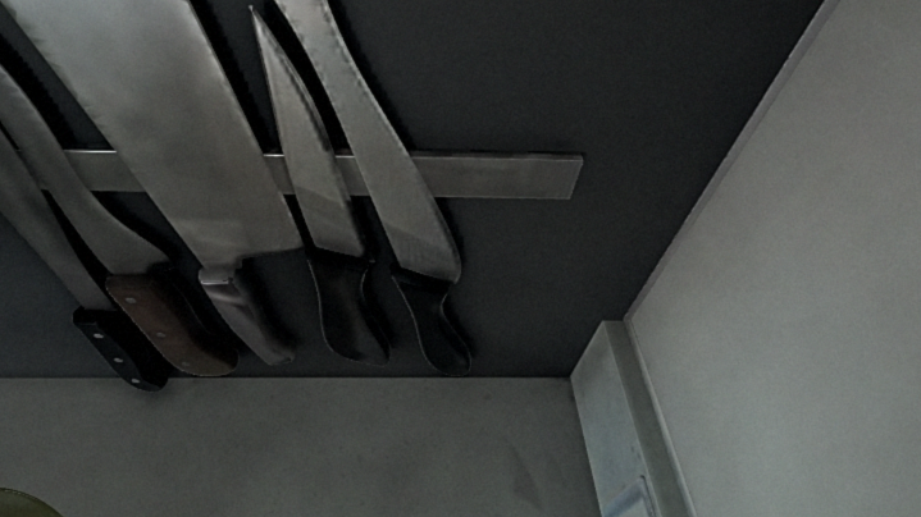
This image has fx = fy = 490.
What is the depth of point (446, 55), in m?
0.214
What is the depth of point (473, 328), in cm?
38.3
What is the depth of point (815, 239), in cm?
20.9
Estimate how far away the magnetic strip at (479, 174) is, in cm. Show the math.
True size ≈ 8.2 cm
Edges: (420, 173), (577, 176)
Size in the image = √((577 - 420)² + (176 - 173)²) = 157 px
Distance = focal length · true size / size in the image = 490 · 8.2 / 157 = 25.6 cm
